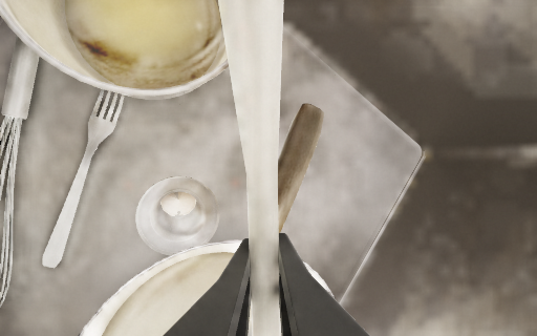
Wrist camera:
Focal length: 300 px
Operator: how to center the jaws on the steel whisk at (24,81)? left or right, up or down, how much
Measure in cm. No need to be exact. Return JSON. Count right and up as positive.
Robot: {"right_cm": -22, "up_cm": 2}
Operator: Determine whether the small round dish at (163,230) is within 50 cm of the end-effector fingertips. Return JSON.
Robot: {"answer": true}
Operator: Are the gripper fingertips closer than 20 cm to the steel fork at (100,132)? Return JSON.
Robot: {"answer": false}
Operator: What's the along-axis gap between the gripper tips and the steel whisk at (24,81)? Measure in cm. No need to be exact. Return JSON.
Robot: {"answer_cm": 18}
